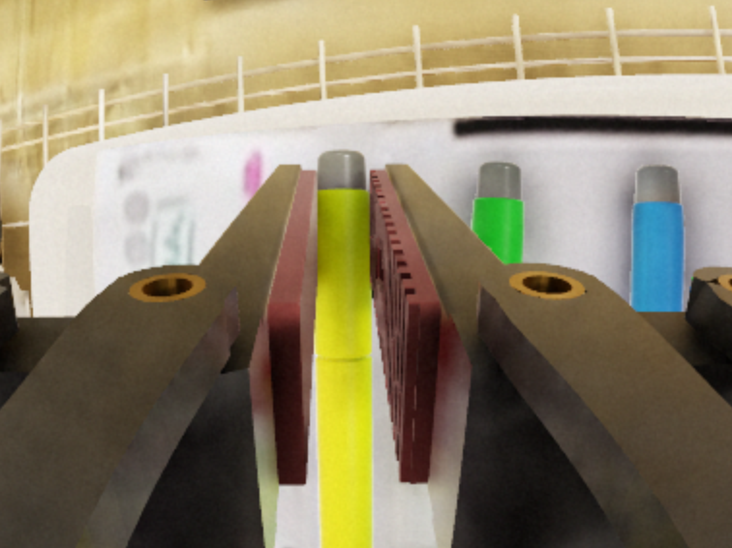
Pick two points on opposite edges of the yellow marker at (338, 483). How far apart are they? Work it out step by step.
Actual size ≈ 1.1 cm
Opposite edges: (317, 484), (373, 483)
Apparent size = √((373 − 317)² + (484 − 483)²) = 56 px
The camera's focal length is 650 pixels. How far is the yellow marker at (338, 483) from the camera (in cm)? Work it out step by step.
Distance from the camera = focal length × actual size / apparent size = 650 × 1.1 / 56 = 12.8 cm
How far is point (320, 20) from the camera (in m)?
0.242
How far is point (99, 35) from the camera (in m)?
0.279
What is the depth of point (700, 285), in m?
0.051
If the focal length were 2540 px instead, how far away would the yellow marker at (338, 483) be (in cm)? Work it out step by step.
Distance from the camera = focal length × actual size / apparent size = 2540 × 1.1 / 56 = 49.9 cm
